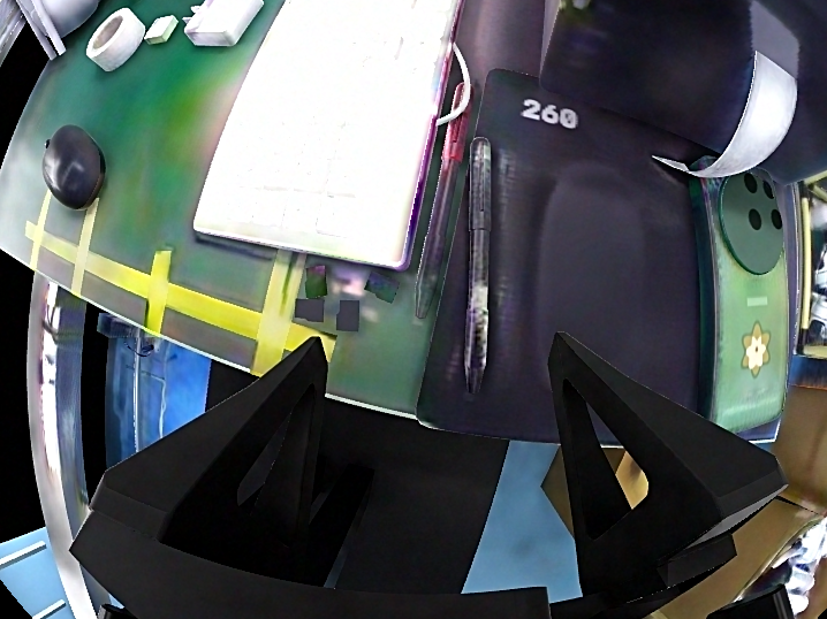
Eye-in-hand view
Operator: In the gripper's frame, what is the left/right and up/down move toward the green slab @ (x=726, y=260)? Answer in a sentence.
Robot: To line the gripper up with the green slab @ (x=726, y=260), it should move 16.2 centimeters right and 0.1 centimeters up.
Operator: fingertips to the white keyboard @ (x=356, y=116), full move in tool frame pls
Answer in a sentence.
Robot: My fingers reach the white keyboard @ (x=356, y=116) once I move 3.8 centimeters left, 5.3 centimeters up and 10.2 centimeters forward.
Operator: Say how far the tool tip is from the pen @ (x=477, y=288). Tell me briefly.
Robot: Straight-line range from the fingertips to the pen @ (x=477, y=288): 5.8 centimeters.
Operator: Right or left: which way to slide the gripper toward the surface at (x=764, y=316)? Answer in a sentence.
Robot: Relative to the end effector, the surface at (x=764, y=316) falls on the right.
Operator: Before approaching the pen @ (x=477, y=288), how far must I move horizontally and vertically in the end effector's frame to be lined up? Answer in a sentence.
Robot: It's 1.9 centimeters right and 1.4 centimeters down in the gripper's frame.
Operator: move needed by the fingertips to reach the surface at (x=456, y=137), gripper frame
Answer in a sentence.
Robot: For the jaws to reach the surface at (x=456, y=137), they need to travel 1.1 centimeters right, 4.3 centimeters up and 10.1 centimeters forward.
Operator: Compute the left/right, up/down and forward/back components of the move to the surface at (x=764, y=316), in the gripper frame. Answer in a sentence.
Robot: It's 19.5 centimeters right, 2.5 centimeters down and 3.0 centimeters forward in the gripper's frame.
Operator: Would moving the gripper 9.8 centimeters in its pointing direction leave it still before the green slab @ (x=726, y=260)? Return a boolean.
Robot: false
